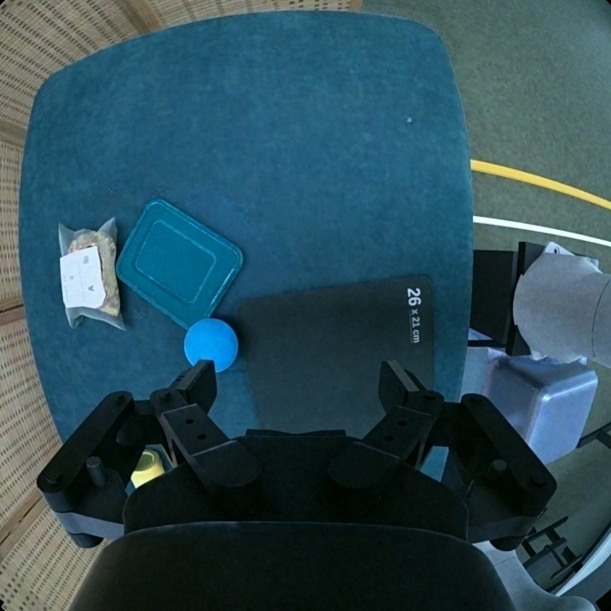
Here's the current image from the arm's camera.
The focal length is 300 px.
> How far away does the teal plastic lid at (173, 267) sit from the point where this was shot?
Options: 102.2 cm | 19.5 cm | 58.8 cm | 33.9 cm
33.9 cm
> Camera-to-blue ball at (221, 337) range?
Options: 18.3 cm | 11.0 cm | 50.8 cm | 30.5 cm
30.5 cm
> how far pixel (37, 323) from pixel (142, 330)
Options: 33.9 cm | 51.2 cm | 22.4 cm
22.4 cm
